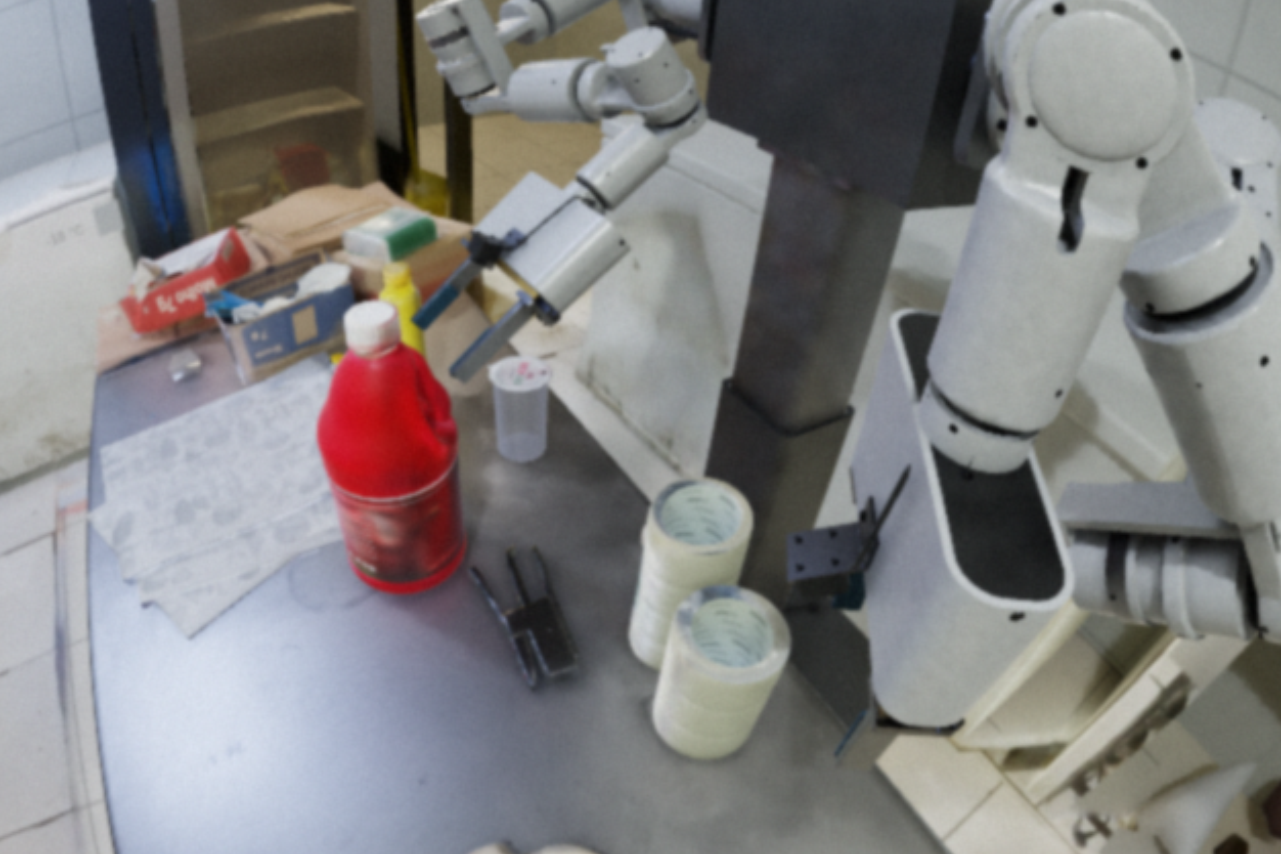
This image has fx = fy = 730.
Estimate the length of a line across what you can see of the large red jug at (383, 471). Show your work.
Physical size: about 12.5 cm
Opposite edges: (329, 484), (458, 454)
Size in the image = sqrt((458 - 329)^2 + (484 - 454)^2) = 132 px
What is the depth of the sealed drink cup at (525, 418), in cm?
90.4
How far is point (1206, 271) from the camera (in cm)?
17.0
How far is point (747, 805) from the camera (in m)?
0.608
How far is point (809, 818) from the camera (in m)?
0.601
